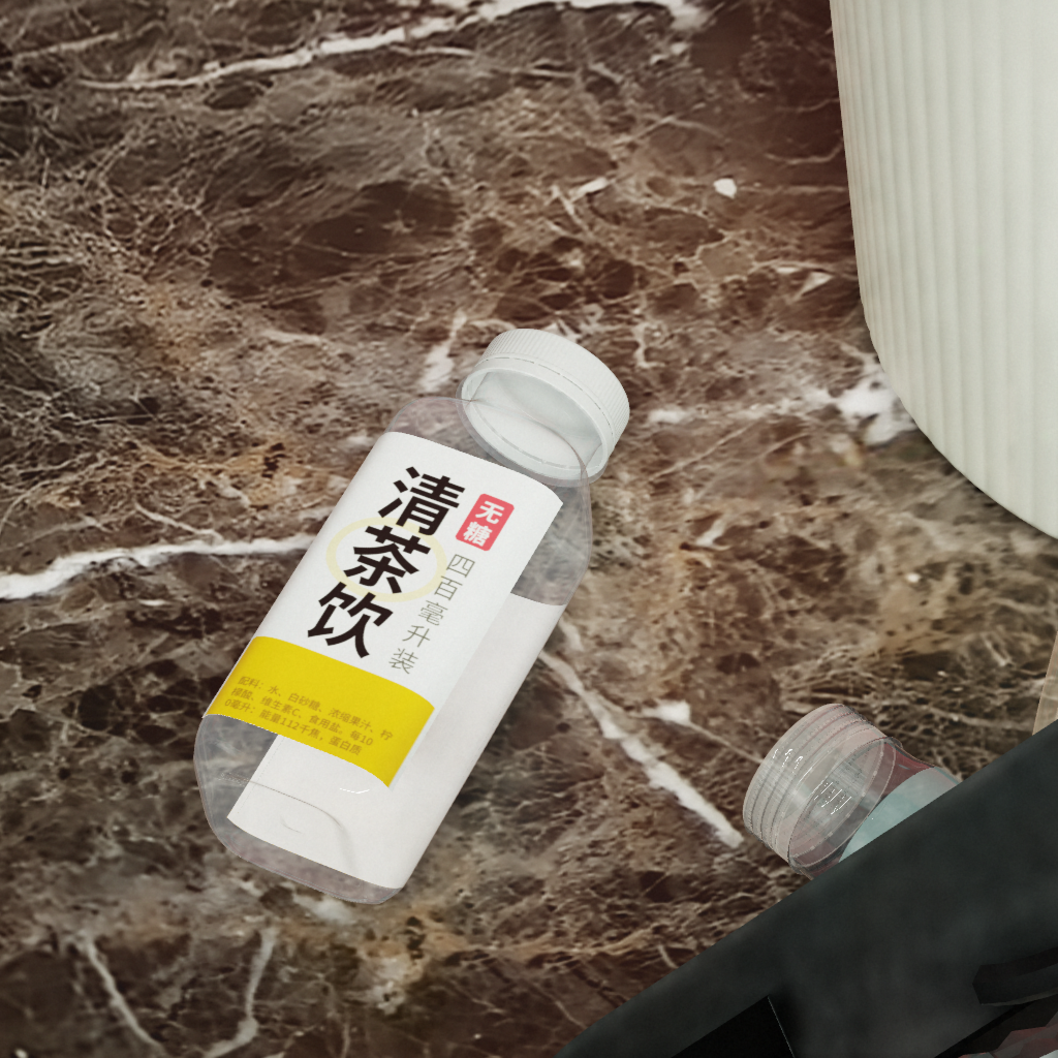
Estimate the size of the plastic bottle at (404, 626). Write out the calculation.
Actual size ≈ 14.1 cm
Endpoints: (264, 868), (546, 383)
Apparent size = √((546 − 264)² + (868 − 383)²) = 561 px
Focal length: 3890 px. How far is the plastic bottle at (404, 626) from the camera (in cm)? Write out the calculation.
Depth = focal length × actual size ÷ apparent size = 3890 × 14.1 ÷ 561 = 97.8 cm
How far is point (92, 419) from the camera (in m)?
1.03
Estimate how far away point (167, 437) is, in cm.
102.3
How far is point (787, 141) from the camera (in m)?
1.07
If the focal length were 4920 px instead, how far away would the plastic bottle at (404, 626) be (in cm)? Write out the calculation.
Depth = focal length × actual size ÷ apparent size = 4920 × 14.1 ÷ 561 = 123.7 cm
